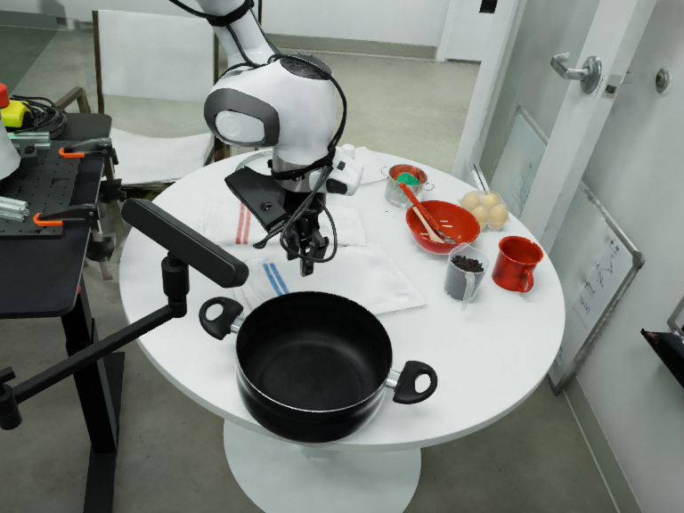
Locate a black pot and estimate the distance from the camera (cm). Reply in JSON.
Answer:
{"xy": [299, 338], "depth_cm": 106.5}

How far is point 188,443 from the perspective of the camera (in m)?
1.675

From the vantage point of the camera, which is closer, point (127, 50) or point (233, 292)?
point (233, 292)

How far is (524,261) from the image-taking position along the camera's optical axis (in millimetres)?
1277

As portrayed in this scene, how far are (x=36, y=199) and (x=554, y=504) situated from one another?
4.871 feet

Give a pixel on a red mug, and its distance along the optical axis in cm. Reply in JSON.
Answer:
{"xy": [524, 256], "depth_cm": 127.2}

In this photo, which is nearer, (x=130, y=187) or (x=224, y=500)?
(x=224, y=500)

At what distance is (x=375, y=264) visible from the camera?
1.254 m

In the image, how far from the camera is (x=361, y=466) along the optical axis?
5.507 feet

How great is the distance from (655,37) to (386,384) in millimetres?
1270

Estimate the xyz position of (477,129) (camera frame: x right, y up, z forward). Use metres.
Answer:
(0.525, 0.491, 2.352)

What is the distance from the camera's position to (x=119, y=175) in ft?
6.263

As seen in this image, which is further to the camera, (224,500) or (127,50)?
(127,50)

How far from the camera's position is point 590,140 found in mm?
1559

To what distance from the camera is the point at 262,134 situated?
2.649 feet

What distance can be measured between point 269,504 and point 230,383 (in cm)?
72.3

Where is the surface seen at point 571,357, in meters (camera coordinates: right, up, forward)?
(0.713, -0.314, 1.891)

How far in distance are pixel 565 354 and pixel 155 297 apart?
1343 mm

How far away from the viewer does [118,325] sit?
1.976 m

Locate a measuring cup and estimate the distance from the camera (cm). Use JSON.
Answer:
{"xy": [464, 285], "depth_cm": 116.5}

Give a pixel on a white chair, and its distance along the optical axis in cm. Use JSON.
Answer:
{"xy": [171, 54], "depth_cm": 219.1}
